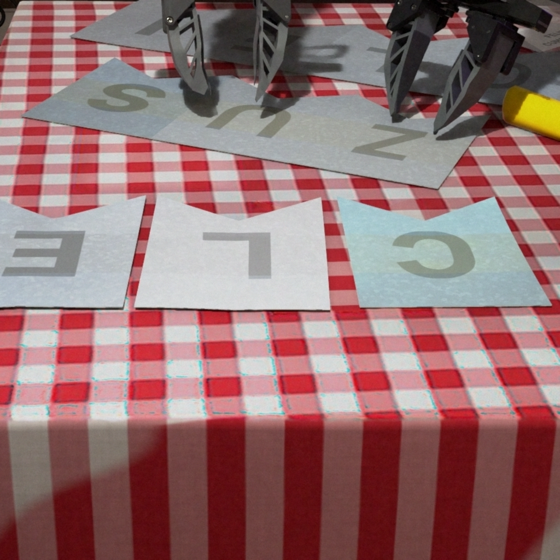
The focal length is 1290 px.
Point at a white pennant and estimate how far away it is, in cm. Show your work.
Location: (259, 268)
Edges: (146, 252), (326, 254)
Span in the image = √((326 − 146)² + (254 − 252)²) = 180 px
Real span ≈ 11.5 cm
Distance = focal length × real span ÷ span in the image = 1290 × 11.5 ÷ 180 = 82.4 cm
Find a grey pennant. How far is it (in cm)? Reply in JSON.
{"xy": [397, 145], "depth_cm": 98.8}
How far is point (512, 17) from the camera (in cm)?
94.9
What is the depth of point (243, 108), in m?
1.05
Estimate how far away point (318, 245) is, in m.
0.83
